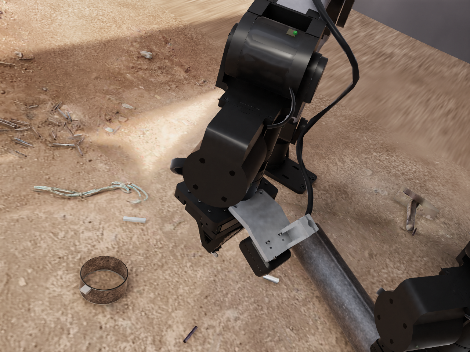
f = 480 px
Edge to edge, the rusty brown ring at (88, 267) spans 5.7 centimetres.
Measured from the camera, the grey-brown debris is 91.5 centimetres away.
